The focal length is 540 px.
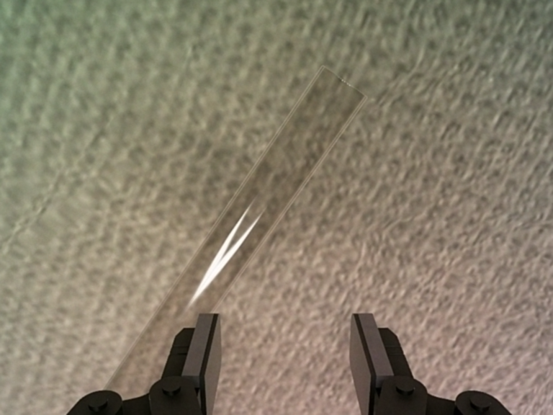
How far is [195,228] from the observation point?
0.722ft

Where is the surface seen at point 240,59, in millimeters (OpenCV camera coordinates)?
(-13, -55, 200)

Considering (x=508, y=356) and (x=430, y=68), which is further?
(x=508, y=356)

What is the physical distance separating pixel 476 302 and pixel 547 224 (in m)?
0.044

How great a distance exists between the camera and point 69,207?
0.216 metres

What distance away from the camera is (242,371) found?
0.795 ft

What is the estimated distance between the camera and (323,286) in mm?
230

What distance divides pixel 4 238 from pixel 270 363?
0.124 meters

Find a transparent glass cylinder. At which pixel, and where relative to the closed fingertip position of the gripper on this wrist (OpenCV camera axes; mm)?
[226, 265], offset (-22, -25, 15)

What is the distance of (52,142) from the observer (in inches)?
8.20

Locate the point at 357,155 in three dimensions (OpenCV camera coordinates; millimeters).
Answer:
(32, -20, 212)

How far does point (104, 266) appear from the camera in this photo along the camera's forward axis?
225 mm

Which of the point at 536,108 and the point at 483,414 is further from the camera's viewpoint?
the point at 536,108

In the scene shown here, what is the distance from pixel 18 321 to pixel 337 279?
0.452ft

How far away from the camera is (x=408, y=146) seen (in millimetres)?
211

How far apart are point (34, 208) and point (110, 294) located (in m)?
0.047

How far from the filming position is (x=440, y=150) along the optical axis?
212 mm

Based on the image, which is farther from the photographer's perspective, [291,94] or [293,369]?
[293,369]
